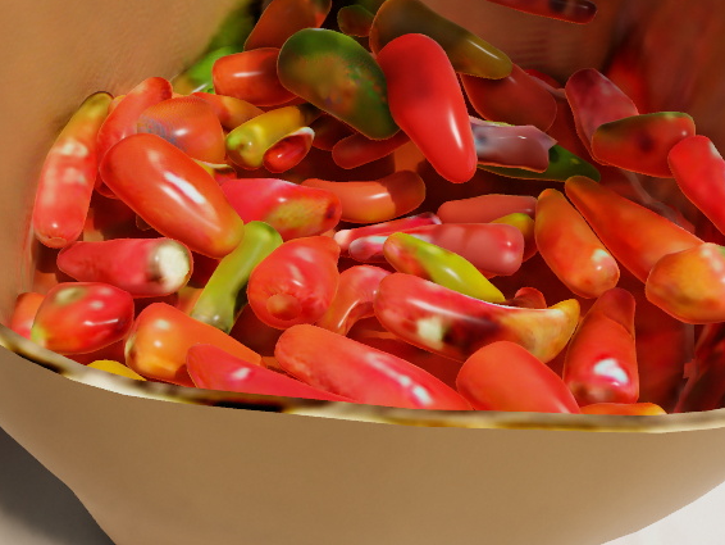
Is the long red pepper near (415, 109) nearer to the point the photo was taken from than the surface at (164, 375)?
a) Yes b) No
b
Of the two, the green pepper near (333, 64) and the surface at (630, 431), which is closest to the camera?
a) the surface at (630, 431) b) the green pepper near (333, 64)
a
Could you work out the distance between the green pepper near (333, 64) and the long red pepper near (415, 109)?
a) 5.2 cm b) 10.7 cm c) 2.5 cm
a
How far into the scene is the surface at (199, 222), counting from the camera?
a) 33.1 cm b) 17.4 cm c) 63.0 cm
a
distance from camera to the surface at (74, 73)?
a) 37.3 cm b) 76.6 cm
a
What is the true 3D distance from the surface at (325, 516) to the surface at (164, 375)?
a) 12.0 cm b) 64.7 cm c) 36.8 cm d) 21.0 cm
a
